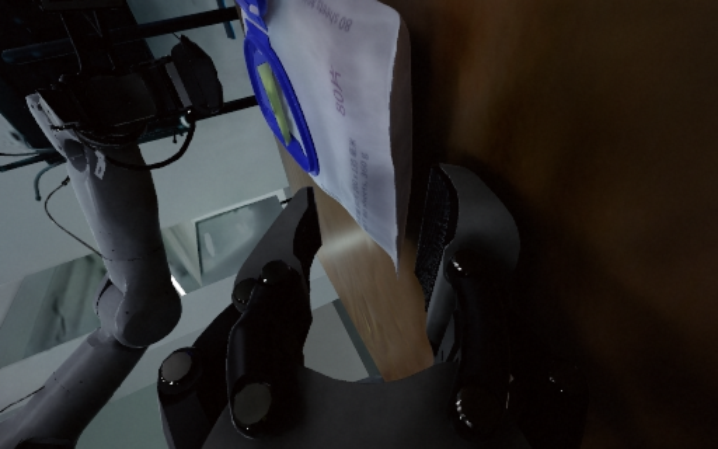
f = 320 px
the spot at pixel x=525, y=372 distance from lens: 80mm.
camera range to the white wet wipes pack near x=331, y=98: 125mm.
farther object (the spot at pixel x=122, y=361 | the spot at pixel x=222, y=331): The spot at pixel x=122, y=361.
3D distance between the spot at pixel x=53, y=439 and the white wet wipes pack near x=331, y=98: 671mm.
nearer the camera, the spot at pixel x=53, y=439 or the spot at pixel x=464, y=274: The spot at pixel x=464, y=274.
